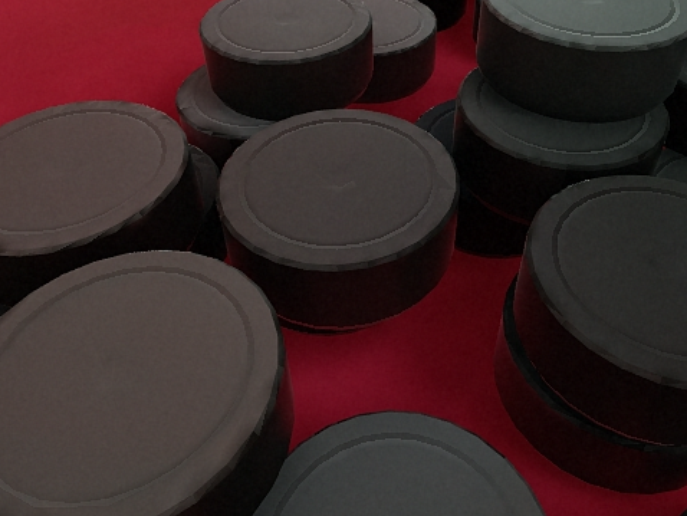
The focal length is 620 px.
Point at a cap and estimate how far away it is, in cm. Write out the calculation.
Location: (367, 189)
Edge pixels: (221, 219), (457, 219)
Size in the image = 457 − 221 = 236 px
Real size ≈ 3.1 cm
Distance from the camera = focal length × real size ÷ size in the image = 620 × 3.1 ÷ 236 = 8.1 cm
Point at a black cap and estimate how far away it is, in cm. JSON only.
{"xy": [582, 52], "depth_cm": 9.0}
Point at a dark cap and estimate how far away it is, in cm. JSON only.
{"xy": [127, 370], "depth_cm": 6.6}
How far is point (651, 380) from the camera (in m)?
0.065
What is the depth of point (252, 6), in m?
0.129
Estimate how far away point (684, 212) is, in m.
0.084
